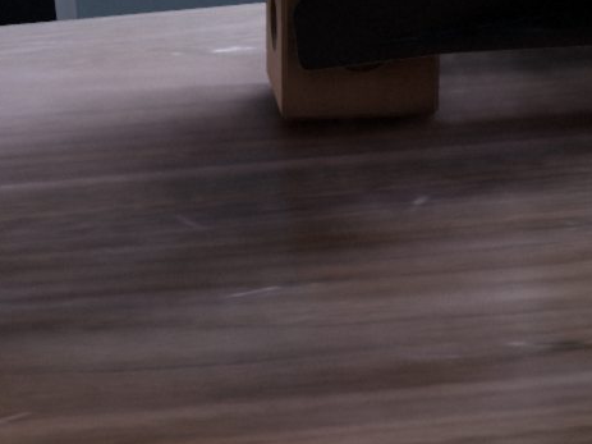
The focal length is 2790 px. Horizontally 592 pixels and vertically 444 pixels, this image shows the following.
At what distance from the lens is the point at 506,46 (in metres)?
0.516

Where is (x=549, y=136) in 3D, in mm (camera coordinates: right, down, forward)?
(47, -16, 517)

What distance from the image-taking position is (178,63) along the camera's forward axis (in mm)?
577

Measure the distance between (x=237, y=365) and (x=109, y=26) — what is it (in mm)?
193

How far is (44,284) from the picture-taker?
1.530ft

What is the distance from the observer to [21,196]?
508mm

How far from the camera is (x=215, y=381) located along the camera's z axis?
423 millimetres

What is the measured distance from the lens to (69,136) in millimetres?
538

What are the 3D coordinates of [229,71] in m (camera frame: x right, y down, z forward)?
(-0.014, -0.031, 0.570)

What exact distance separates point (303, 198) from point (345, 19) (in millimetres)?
41

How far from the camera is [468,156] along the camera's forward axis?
20.06 inches

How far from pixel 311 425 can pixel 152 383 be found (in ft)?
0.101

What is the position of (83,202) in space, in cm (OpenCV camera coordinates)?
(-3.8, -0.3, 50.2)

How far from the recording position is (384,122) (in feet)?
1.744

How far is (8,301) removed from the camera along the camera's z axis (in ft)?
1.511
